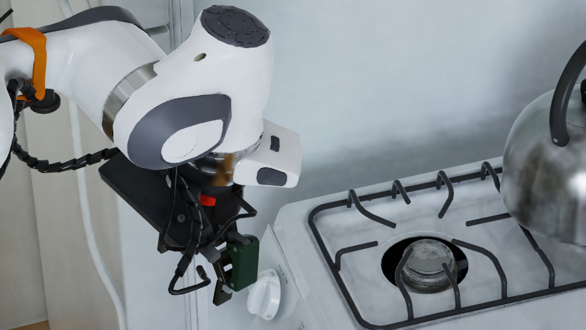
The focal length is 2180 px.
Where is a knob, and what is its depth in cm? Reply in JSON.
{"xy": [268, 285], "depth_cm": 256.4}
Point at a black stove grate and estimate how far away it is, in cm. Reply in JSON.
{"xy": [516, 298], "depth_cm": 247.9}
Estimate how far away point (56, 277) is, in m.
3.48
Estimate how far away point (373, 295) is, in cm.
252.8
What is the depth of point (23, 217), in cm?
364.8
